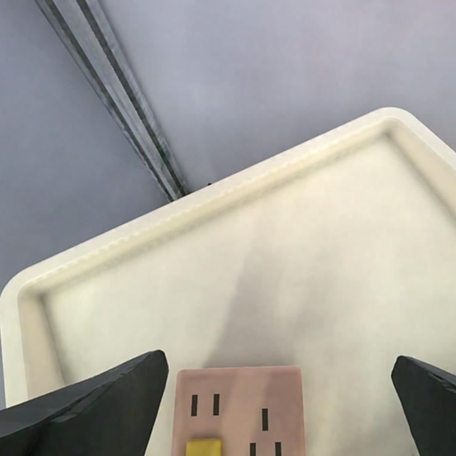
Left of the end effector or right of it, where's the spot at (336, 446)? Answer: That's right.
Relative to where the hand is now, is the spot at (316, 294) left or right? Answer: Right for the spot at (316, 294).
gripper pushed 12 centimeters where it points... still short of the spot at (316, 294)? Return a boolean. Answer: False
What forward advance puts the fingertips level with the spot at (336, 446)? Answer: It's 0.6 centimeters.
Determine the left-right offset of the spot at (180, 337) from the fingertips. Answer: 5.5 centimeters left or so.
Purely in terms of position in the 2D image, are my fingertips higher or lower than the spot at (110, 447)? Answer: In the 2D image, the fingertips appear higher than the spot at (110, 447).
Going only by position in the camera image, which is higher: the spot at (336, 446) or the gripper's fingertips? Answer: In the camera image, the gripper's fingertips appear higher than the spot at (336, 446).
